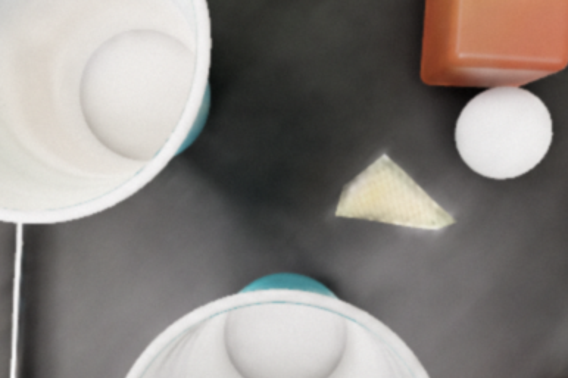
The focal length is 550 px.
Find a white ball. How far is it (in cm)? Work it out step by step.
Position in the image: (499, 118)
Edge pixels: (503, 86), (503, 177)
Size in the image = 177 - 86 = 91 px
Actual size ≈ 3.8 cm
Depth = focal length × actual size / size in the image = 550 × 3.8 / 91 = 23.0 cm
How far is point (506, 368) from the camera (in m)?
0.273
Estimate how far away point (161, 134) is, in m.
0.258
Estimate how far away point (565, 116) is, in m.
0.260
